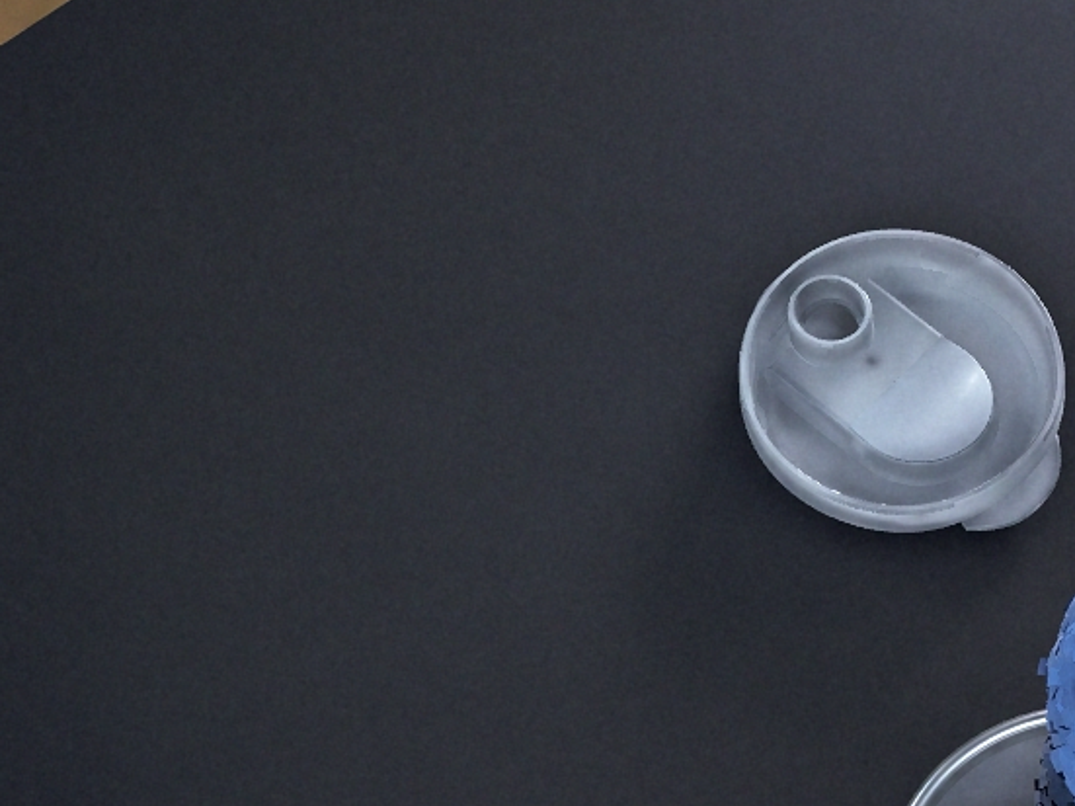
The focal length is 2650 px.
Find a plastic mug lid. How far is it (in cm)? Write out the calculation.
Position in the image: (888, 377)
Edges: (739, 381), (1064, 381)
Apparent size = 1064 − 739 = 325 px
Physical size ≈ 8.5 cm
Distance from the camera = focal length × physical size ÷ apparent size = 2650 × 8.5 ÷ 325 = 69.3 cm
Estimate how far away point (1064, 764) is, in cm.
43.4
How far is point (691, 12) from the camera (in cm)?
78.5
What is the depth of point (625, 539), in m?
0.698
